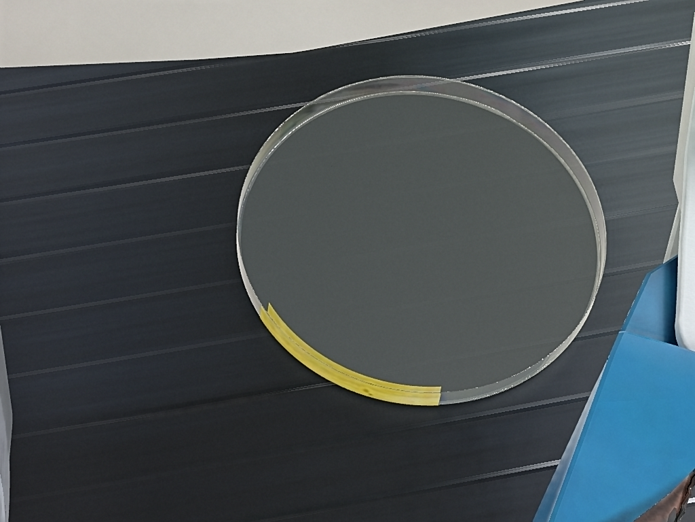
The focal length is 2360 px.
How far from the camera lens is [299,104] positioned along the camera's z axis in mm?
608

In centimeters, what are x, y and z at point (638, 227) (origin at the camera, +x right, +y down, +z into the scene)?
(7.3, -0.8, 59.6)

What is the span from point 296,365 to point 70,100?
9.5 centimetres

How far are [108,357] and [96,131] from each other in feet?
0.214

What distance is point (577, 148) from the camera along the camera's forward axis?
1.992 feet

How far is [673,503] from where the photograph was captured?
0.396 metres

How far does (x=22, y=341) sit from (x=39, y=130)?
0.061m

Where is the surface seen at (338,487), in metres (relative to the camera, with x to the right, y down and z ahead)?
(-0.002, 0.053, 0.554)

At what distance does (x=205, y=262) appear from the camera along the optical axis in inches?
22.92

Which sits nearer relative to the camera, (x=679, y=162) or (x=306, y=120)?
(x=679, y=162)

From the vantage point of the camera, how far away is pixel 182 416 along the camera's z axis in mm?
560

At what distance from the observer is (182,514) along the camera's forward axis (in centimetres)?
54.7

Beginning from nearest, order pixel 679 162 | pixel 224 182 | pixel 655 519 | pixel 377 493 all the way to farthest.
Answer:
pixel 655 519
pixel 679 162
pixel 377 493
pixel 224 182

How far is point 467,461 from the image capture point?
22.02 inches

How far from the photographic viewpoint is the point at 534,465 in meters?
0.560

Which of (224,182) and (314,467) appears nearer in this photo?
(314,467)

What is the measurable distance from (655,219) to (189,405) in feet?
0.424
